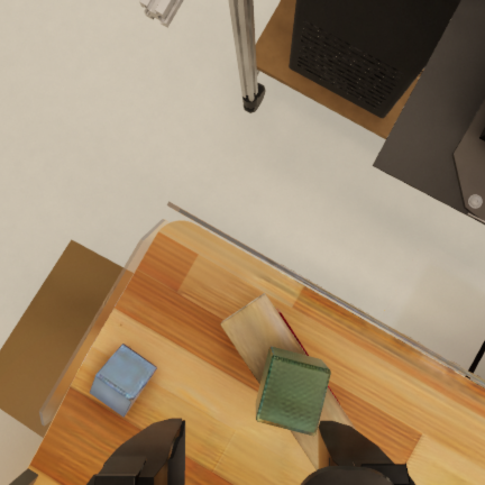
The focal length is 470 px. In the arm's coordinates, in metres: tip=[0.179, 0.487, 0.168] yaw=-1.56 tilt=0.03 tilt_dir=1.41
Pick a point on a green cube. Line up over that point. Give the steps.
Green cube: pixel (287, 392)
Spot straight below the gripper: (258, 360)
Gap right in the image ≈ 0.015 m
Gap up in the image ≈ 0.007 m, after correcting for the viewing angle (in raw pixels, the point is below the landing spot)
Image right, in the arm's axes = (cos(yaw), sin(yaw)) = (cos(-1.56), sin(-1.56)) = (0.011, -1.000)
Image up, in the arm's axes = (-sin(yaw), cos(yaw)) = (1.000, 0.011)
Move = gap right × image right + gap up × image up = 0.015 × (0.011, -1.000) + 0.007 × (1.000, 0.011) = (0.007, -0.015) m
New position = tip + move = (0.179, 0.487) + (0.007, -0.015) = (0.186, 0.472) m
Length of the move = √(0.007² + (-0.015)²) = 0.017 m
Lined up before moving (within 0.02 m)? 0.017 < 0.02, so yes
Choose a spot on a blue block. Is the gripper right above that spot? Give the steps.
Blue block: pixel (124, 378)
Spot straight below the gripper: (258, 360)
Gap right in the image ≈ -0.086 m
Gap up in the image ≈ -0.009 m
Image right, in the arm's axes = (cos(yaw), sin(yaw)) = (cos(-1.56), sin(-1.56)) = (0.011, -1.000)
Image up, in the arm's axes = (-sin(yaw), cos(yaw)) = (1.000, 0.011)
Move = gap right × image right + gap up × image up = -0.086 × (0.011, -1.000) + (-0.009) × (1.000, 0.011) = (-0.010, 0.086) m
New position = tip + move = (0.179, 0.487) + (-0.010, 0.086) = (0.169, 0.573) m
Length of the move = √((-0.010)² + 0.086²) = 0.087 m
Lined up (within 0.02 m)? 0.087 ≥ 0.02, so no
